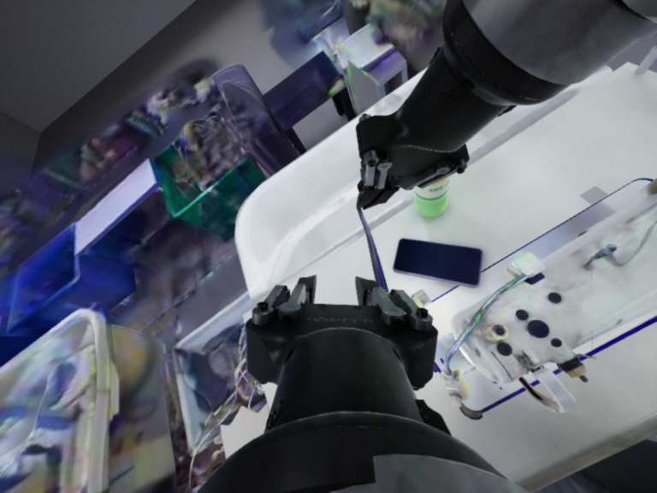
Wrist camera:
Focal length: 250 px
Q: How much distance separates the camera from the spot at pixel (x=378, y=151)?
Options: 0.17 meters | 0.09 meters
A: 0.17 meters
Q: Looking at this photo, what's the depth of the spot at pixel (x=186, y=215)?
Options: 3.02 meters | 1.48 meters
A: 1.48 meters
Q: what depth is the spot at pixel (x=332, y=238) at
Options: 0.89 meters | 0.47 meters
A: 0.89 meters
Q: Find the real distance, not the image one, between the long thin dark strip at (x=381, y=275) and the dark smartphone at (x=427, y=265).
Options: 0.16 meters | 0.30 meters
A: 0.30 meters
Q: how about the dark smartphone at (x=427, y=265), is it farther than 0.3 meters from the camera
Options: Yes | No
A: Yes
